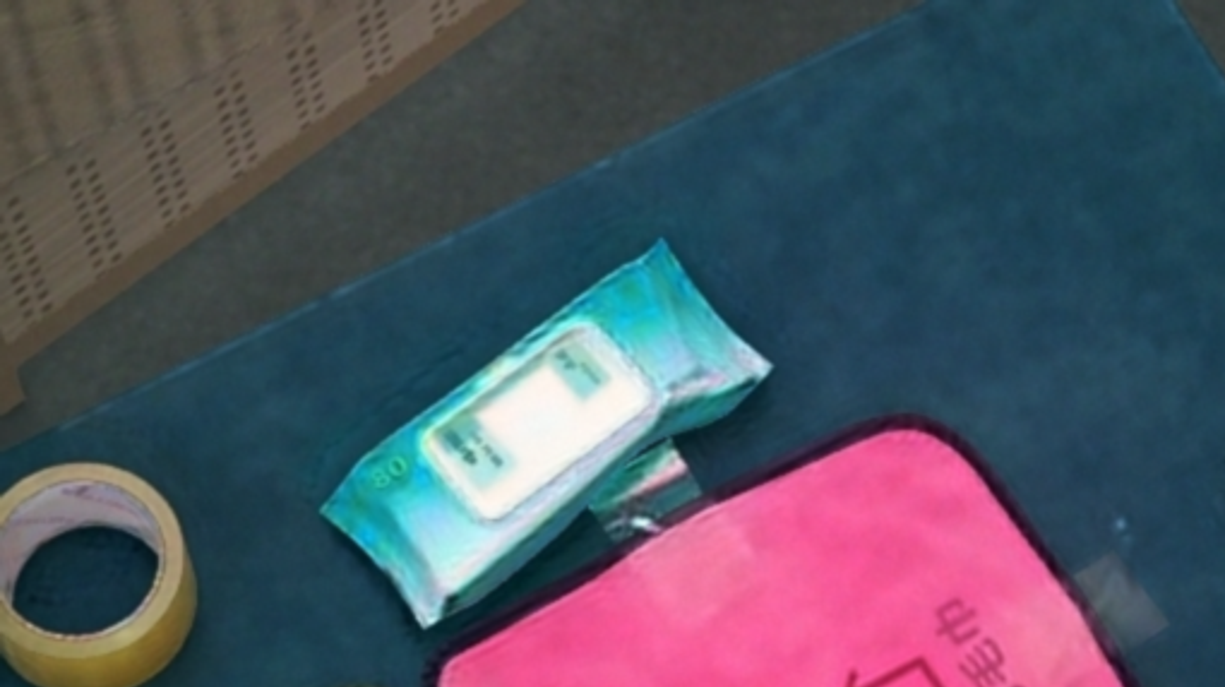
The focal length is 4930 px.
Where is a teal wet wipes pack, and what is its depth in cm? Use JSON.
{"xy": [510, 472], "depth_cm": 234.5}
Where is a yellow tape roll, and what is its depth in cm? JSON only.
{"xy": [92, 484], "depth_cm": 233.5}
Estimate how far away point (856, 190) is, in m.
2.452
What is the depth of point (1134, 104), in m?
2.470
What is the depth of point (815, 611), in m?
2.361
